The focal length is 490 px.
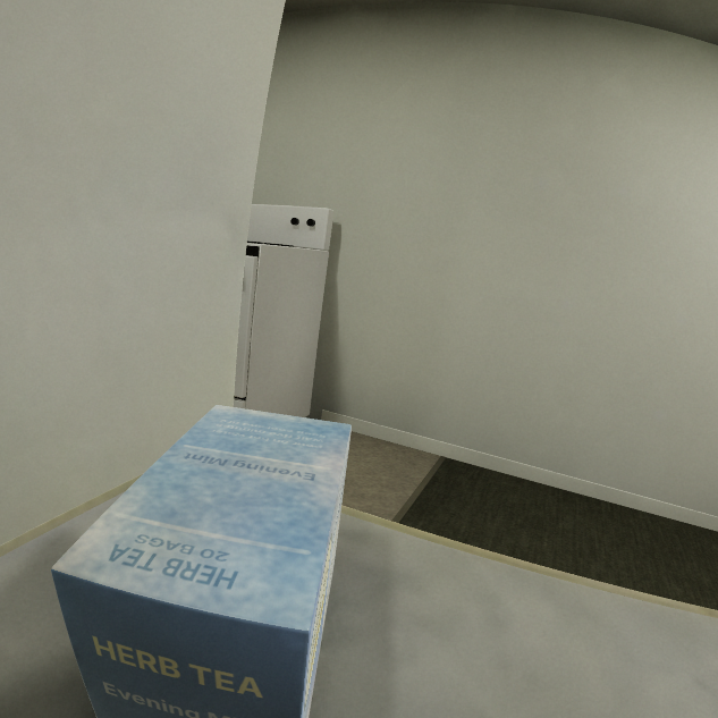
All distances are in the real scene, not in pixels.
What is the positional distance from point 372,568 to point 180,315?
0.38 m

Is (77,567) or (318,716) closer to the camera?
(77,567)

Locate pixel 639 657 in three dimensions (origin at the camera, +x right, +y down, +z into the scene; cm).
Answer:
(14.2, 14.3, 18.0)

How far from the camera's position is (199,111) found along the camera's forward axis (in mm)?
464

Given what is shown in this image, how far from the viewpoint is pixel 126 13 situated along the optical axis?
33.7 centimetres

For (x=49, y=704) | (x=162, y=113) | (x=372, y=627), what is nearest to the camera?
(x=49, y=704)

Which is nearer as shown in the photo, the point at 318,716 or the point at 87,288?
the point at 318,716

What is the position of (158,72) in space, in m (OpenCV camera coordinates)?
(-0.193, -0.289, 0.397)

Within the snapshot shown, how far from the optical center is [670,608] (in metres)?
0.22

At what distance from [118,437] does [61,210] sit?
0.24m

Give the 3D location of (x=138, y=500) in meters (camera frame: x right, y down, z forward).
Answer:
(-0.063, 0.039, 0.125)

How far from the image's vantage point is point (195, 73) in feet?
1.45

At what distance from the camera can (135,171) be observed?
1.349 feet

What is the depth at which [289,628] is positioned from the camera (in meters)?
0.09

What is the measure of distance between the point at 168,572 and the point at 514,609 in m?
0.19

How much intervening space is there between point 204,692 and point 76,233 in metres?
0.39

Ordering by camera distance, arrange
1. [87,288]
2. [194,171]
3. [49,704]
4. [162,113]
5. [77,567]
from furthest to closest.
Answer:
[194,171] > [162,113] > [87,288] > [49,704] > [77,567]

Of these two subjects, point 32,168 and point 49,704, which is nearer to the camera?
point 49,704

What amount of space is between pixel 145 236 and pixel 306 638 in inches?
17.65

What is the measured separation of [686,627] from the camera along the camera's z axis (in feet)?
0.66

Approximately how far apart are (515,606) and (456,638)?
45 millimetres

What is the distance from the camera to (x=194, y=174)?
48.6 cm

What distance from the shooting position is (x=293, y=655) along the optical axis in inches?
3.50
